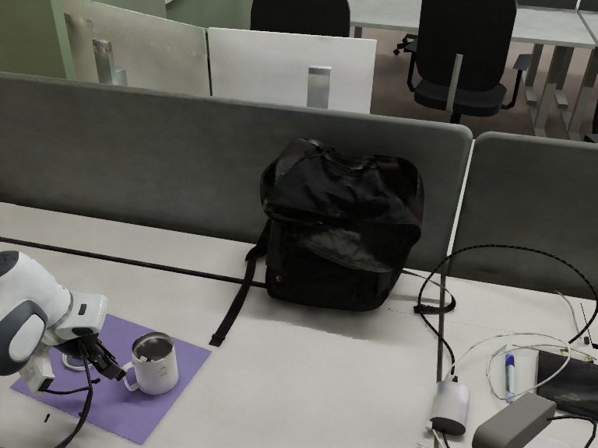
Prompt: 0.04 meters wide hole, the hub at <444, 401> pass or not
Response: no

Prompt: how long the hub at <444, 401> is?
Response: 0.10 meters

